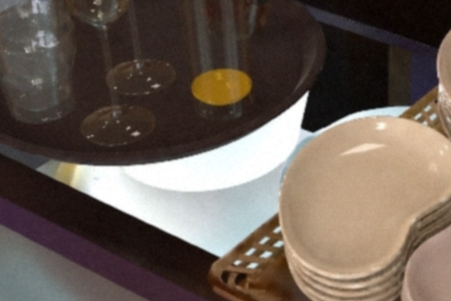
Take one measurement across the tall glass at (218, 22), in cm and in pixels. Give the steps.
Actual size ≈ 5.7 cm
Edges: (181, 25), (248, 20)
Size in pixels = sqrt((248 - 181)^2 + (25 - 20)^2) = 67 px
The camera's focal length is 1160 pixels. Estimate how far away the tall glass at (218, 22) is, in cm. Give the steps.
Distance from the camera = focal length * actual size / size in pixels = 1160 * 5.7 / 67 = 98.7 cm
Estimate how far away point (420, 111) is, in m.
1.045
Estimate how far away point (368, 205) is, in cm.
88.5
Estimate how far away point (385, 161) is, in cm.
93.2
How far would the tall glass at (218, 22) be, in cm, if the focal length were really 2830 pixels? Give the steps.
Distance from the camera = focal length * actual size / size in pixels = 2830 * 5.7 / 67 = 240.8 cm
